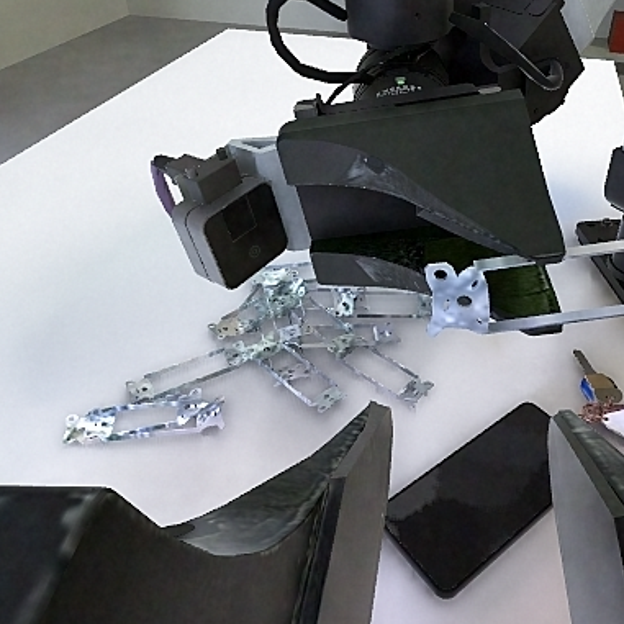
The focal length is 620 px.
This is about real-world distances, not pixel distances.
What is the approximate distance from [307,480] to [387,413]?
45mm

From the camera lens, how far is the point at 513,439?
474mm

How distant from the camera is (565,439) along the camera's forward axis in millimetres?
114

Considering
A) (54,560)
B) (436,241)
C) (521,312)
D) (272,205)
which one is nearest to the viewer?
(54,560)

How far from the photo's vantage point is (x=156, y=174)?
31.7 cm

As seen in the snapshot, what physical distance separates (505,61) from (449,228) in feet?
0.549

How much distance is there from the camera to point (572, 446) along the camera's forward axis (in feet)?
0.358

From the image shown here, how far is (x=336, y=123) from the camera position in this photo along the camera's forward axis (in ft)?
0.794

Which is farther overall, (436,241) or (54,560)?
(436,241)

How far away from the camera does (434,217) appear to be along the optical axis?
221 millimetres

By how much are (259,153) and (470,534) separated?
29.1 cm

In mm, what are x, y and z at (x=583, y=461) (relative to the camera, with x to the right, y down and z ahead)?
(46, 25, 101)

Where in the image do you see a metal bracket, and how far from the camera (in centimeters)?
(465,316), 21.2 centimeters

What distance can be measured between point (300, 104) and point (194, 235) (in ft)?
0.243

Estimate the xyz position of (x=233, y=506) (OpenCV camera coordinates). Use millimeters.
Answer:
(-10, 26, 91)

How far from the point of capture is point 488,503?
1.428ft

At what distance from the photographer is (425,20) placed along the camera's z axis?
0.290 m

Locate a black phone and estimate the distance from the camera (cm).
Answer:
(423, 521), 43.1 cm

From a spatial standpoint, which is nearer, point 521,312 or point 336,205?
point 521,312
